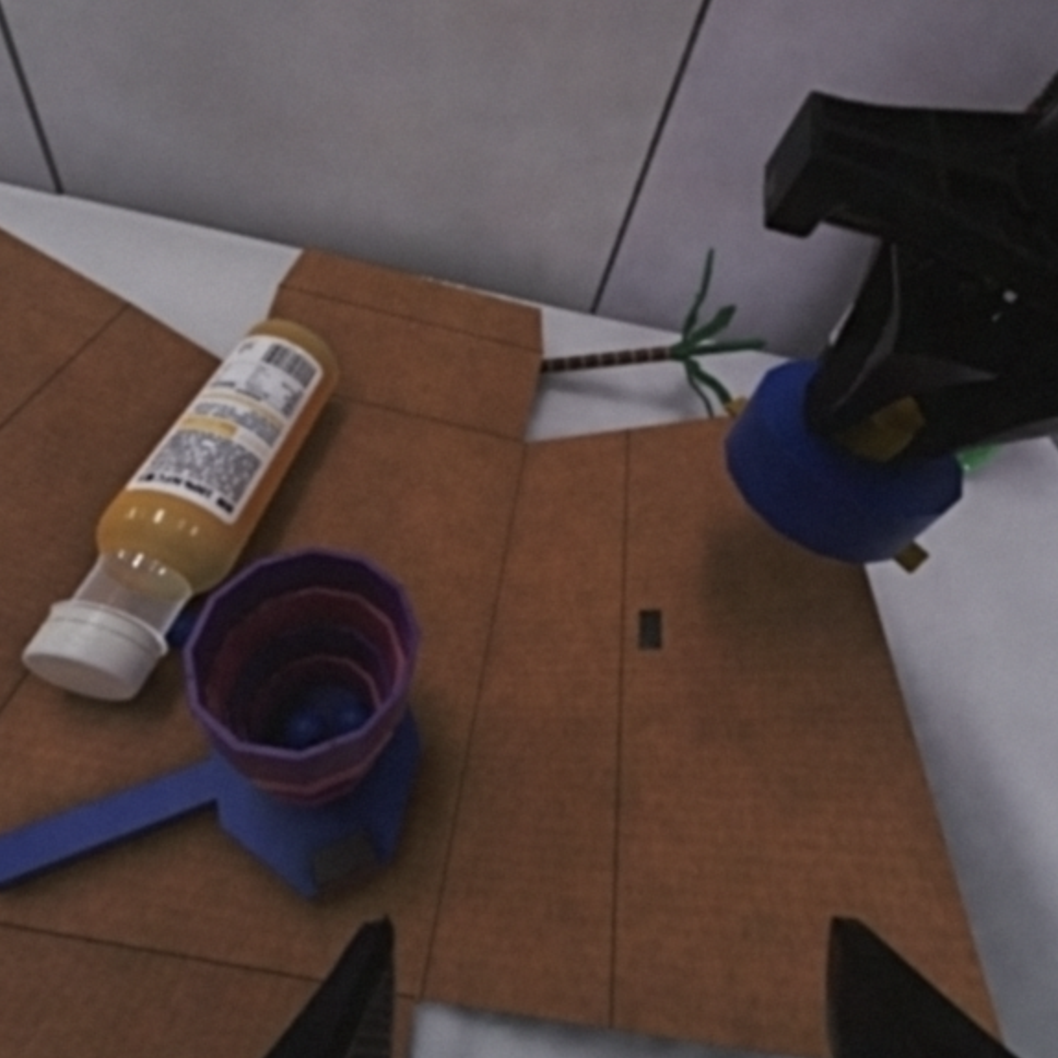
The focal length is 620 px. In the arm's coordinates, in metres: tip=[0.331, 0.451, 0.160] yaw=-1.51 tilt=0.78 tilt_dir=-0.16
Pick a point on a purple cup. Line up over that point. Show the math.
Purple cup: pixel (297, 612)
Where the gripper would land: (488, 994)
Gap right in the image: about -0.080 m
Gap up in the image: about 0.096 m
Image right, in the arm's axes = (cos(yaw), sin(yaw)) = (cos(-1.51), sin(-1.51)) = (0.061, -0.998)
Image up, in the arm's axes = (-sin(yaw), cos(yaw)) = (0.998, 0.061)
Move = gap right * image right + gap up * image up = -0.080 * (0.061, -0.998) + 0.096 * (0.998, 0.061) = (0.091, 0.086) m
Goal = tip + move = (0.331, 0.451) + (0.091, 0.086) = (0.422, 0.537) m
Length of the move = sqrt(0.091^2 + 0.086^2) = 0.125 m
Lined up to begin with (within 0.02 m)? 0.125 >= 0.02, so no
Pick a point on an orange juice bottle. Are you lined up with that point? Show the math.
Orange juice bottle: pixel (163, 507)
Where the gripper would land: (488, 994)
Gap right in the image: about -0.144 m
Gap up in the image: about 0.140 m
Image right, in the arm's axes = (cos(yaw), sin(yaw)) = (cos(-1.51), sin(-1.51)) = (0.061, -0.998)
Image up, in the arm's axes = (-sin(yaw), cos(yaw)) = (0.998, 0.061)
Move = gap right * image right + gap up * image up = -0.144 * (0.061, -0.998) + 0.140 * (0.998, 0.061) = (0.131, 0.152) m
Goal = tip + move = (0.331, 0.451) + (0.131, 0.152) = (0.462, 0.603) m
Length of the move = sqrt(0.131^2 + 0.152^2) = 0.201 m
Lined up (within 0.02 m)? 0.201 >= 0.02, so no
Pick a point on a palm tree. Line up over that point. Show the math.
Palm tree: pixel (638, 358)
Where the gripper would land: (488, 994)
Gap right in the image: about 0.078 m
Gap up in the image: about 0.314 m
Image right, in the arm's axes = (cos(yaw), sin(yaw)) = (cos(-1.51), sin(-1.51)) = (0.061, -0.998)
Image up, in the arm's axes = (-sin(yaw), cos(yaw)) = (0.998, 0.061)
Move = gap right * image right + gap up * image up = 0.078 * (0.061, -0.998) + 0.314 * (0.998, 0.061) = (0.318, -0.059) m
Goal = tip + move = (0.331, 0.451) + (0.318, -0.059) = (0.649, 0.392) m
Length of the move = sqrt(0.318^2 + (-0.059)^2) = 0.323 m
Lined up to begin with (within 0.02 m)? 0.323 >= 0.02, so no
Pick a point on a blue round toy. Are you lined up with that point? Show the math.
Blue round toy: pixel (773, 456)
Where the gripper would land: (488, 994)
Gap right in the image: about 0.062 m
Gap up in the image: about 0.124 m
Image right, in the arm's axes = (cos(yaw), sin(yaw)) = (cos(-1.51), sin(-1.51)) = (0.061, -0.998)
Image up, in the arm's axes = (-sin(yaw), cos(yaw)) = (0.998, 0.061)
Move = gap right * image right + gap up * image up = 0.062 * (0.061, -0.998) + 0.124 * (0.998, 0.061) = (0.128, -0.054) m
Goal = tip + move = (0.331, 0.451) + (0.128, -0.054) = (0.459, 0.397) m
Length of the move = sqrt(0.128^2 + (-0.054)^2) = 0.139 m
Lined up (within 0.02 m)? 0.139 >= 0.02, so no
